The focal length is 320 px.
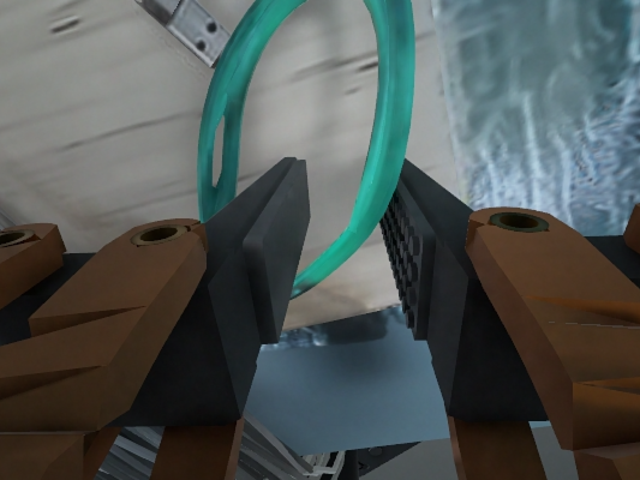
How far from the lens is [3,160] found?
127mm

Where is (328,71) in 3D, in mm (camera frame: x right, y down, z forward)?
(3, -56, 107)

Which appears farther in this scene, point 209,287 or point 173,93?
point 173,93

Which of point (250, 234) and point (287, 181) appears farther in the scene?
point (287, 181)

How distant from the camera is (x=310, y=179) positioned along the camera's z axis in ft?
0.40

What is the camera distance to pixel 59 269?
0.140ft

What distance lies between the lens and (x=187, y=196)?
12.8 cm

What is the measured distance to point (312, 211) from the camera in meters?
0.13

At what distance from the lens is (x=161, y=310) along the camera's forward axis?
28mm

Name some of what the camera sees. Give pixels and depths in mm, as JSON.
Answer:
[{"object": "green ring", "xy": [390, 88], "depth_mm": 61}]

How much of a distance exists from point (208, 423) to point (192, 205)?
99 millimetres

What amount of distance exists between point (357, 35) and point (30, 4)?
0.10 meters

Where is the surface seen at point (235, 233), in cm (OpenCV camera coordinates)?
(-1.3, -0.1, 5.0)

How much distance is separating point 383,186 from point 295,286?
1.41 inches

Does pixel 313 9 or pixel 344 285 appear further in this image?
pixel 344 285

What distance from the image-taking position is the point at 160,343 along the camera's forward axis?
0.088 feet

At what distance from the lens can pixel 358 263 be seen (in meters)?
0.14

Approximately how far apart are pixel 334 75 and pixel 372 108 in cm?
1.7
